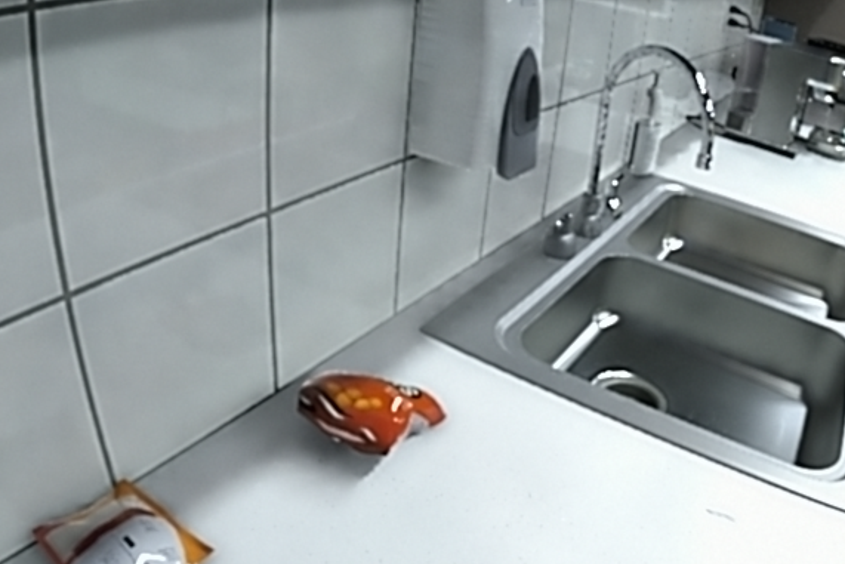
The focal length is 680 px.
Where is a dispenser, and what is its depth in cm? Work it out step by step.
Position in the image: (529, 104)
Edges: (515, 177), (529, 47)
Span in the image = √((529 − 515)² + (177 − 47)²) = 131 px
Actual span ≈ 14.0 cm
Distance = focal length × actual span / span in the image = 680 × 14.0 / 131 = 72.7 cm
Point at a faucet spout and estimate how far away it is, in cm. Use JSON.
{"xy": [629, 56], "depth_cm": 92.1}
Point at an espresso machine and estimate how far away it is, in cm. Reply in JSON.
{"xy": [792, 76], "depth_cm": 161.1}
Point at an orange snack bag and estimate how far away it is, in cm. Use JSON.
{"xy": [370, 409], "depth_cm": 59.0}
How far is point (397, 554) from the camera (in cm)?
50.8
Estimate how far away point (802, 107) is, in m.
1.755
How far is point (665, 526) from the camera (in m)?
0.546
